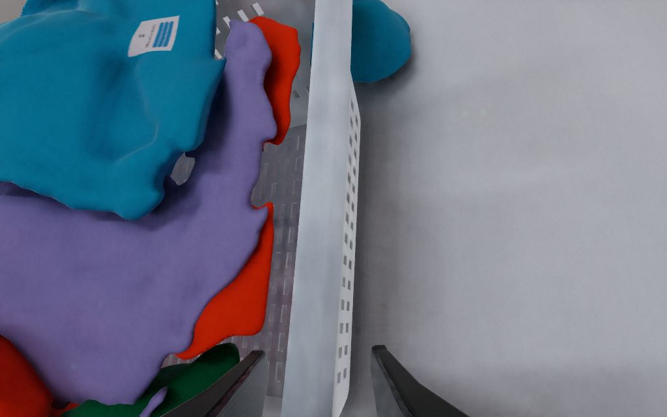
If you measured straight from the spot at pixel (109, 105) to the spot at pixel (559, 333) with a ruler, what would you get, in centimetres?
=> It comes to 20.8cm.
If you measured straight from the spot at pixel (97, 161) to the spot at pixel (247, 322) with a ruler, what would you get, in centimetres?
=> It comes to 8.8cm.
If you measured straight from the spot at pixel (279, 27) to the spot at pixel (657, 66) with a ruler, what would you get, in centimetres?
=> It comes to 17.0cm.
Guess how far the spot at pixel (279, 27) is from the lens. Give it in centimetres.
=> Looks like 19.2cm.
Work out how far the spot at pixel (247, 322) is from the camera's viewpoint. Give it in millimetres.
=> Close to 131mm.
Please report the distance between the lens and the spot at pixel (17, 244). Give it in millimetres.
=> Approximately 167mm.
